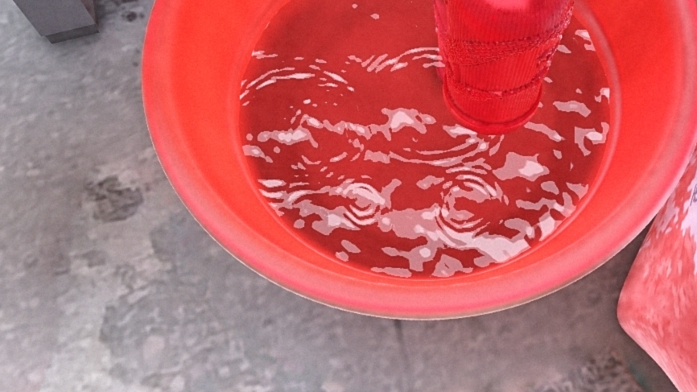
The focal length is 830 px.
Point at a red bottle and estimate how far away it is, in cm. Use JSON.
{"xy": [483, 37], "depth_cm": 51.1}
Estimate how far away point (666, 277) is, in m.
0.617
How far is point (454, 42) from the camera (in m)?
0.548
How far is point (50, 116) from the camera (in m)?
0.821
